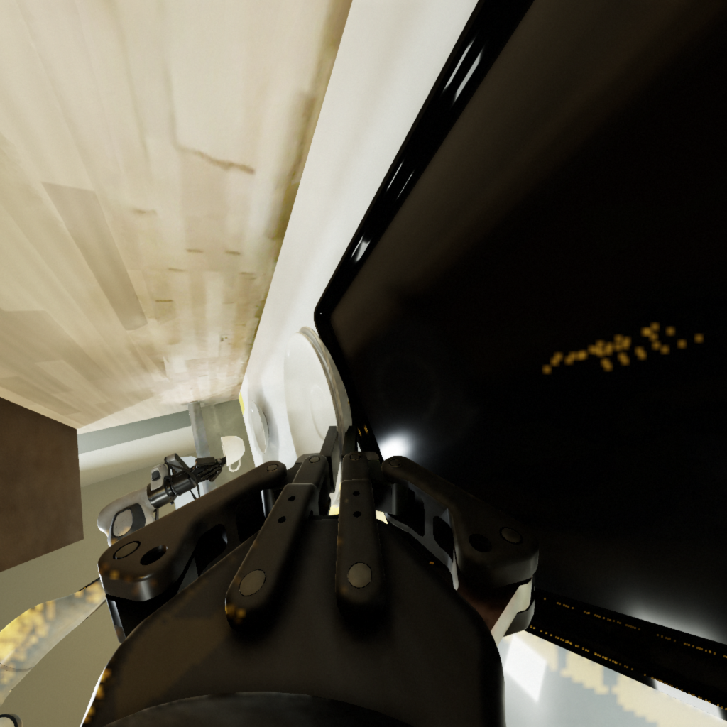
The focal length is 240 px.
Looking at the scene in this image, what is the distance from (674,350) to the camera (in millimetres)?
90

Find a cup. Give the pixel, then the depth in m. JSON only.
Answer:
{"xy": [228, 444], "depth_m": 0.844}

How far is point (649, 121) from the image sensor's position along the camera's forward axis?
8.6 cm

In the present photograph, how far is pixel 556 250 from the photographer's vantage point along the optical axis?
0.112m

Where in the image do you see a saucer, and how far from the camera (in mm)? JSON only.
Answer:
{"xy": [256, 412], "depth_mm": 734}

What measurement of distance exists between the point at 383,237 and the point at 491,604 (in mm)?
218

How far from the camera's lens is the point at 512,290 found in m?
0.130

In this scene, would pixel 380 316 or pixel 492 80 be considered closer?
pixel 492 80

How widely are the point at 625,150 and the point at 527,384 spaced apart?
0.101m

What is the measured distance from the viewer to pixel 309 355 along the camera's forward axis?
0.208 metres

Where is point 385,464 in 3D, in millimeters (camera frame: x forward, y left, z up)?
(106, -10, -45)

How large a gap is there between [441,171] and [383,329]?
0.117 m

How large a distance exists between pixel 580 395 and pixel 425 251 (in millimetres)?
125

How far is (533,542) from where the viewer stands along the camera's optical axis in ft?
0.220

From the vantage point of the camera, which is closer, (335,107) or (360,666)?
(360,666)

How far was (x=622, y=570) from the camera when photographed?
11.2cm

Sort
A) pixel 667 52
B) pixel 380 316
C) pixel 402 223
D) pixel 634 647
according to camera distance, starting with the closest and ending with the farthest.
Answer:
pixel 667 52
pixel 634 647
pixel 402 223
pixel 380 316

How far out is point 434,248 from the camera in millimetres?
163

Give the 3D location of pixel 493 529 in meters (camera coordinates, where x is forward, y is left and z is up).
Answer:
(0.072, -0.039, -0.050)
